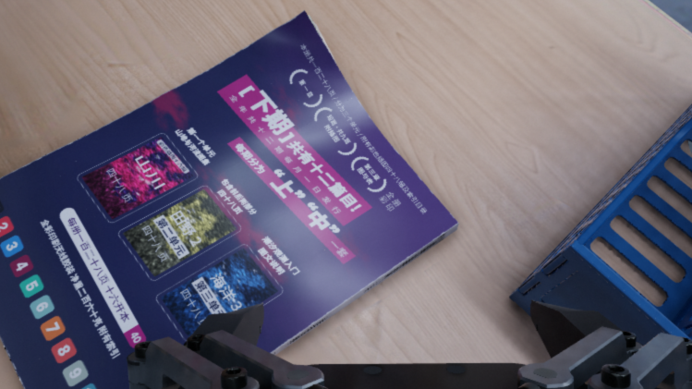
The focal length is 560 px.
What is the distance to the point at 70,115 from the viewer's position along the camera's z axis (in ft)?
1.272

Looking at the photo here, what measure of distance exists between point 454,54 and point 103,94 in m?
0.265

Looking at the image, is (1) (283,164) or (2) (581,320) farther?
(1) (283,164)

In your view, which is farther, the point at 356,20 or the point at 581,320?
the point at 356,20

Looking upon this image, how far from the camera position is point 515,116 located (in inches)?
16.65

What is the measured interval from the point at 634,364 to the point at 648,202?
315mm

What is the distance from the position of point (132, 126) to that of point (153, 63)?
68 millimetres

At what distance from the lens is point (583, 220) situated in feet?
1.245

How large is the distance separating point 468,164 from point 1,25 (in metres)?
0.359

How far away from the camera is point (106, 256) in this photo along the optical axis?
33.4 cm

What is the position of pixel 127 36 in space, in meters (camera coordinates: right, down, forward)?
(-0.165, -0.119, 0.423)

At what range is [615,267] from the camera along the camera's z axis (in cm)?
37.4

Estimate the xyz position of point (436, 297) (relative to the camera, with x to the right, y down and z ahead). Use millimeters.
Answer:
(57, 65, 352)

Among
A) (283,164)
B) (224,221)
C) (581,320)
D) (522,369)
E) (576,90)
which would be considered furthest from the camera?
(576,90)

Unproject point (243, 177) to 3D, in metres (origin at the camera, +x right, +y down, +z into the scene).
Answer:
(-0.067, -0.011, 0.367)

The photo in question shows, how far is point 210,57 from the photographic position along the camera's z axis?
0.422m

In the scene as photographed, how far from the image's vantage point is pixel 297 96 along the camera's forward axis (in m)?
0.390

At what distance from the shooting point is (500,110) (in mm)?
424

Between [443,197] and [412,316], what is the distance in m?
0.088

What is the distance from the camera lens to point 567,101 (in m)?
0.435

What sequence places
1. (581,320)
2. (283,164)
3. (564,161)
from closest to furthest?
1. (581,320)
2. (283,164)
3. (564,161)

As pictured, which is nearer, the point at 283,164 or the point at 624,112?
the point at 283,164

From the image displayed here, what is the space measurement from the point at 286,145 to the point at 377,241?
0.297 feet
